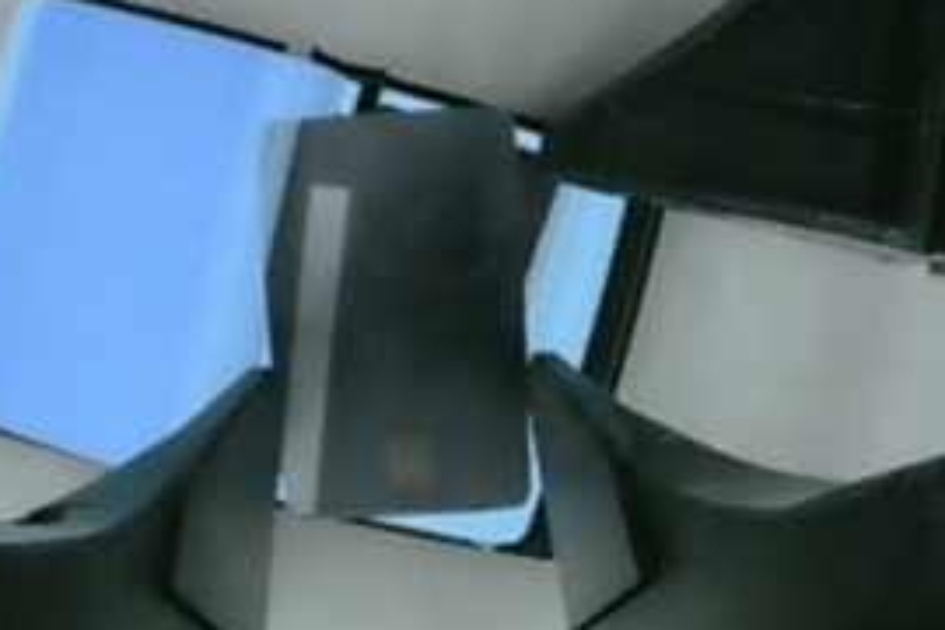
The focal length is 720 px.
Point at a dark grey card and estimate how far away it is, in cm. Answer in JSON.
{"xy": [358, 288], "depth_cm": 14.8}
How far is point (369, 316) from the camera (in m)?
0.15
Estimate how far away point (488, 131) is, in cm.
14.6
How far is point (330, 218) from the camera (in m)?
0.15
